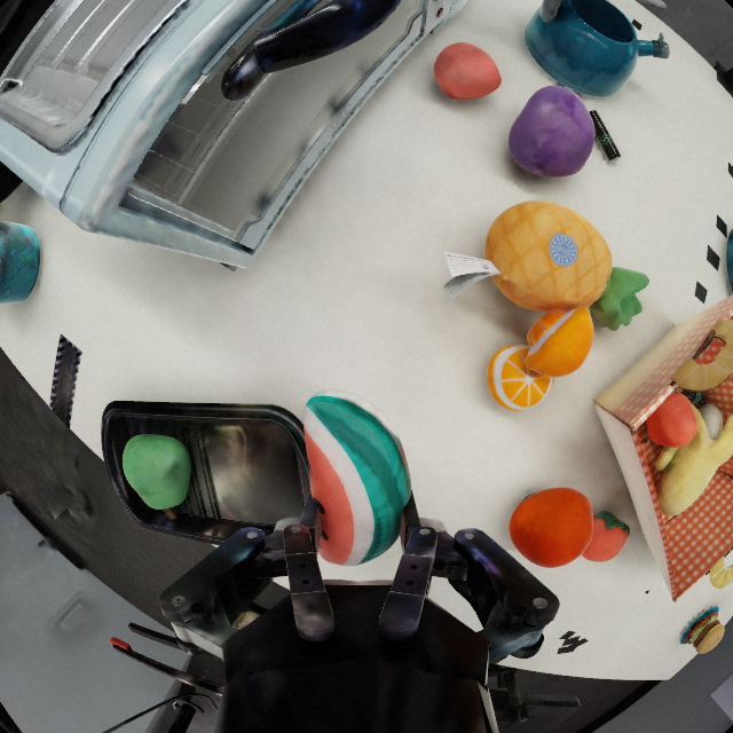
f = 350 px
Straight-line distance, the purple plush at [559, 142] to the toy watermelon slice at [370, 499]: 27.4cm.
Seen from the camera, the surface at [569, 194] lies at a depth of 25.7cm.
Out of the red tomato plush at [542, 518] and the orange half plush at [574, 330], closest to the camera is the orange half plush.
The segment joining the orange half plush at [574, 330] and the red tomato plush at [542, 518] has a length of 15.7cm.
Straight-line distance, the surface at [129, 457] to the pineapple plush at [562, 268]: 38.6cm.
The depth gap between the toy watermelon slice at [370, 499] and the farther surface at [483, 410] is 14.4cm.
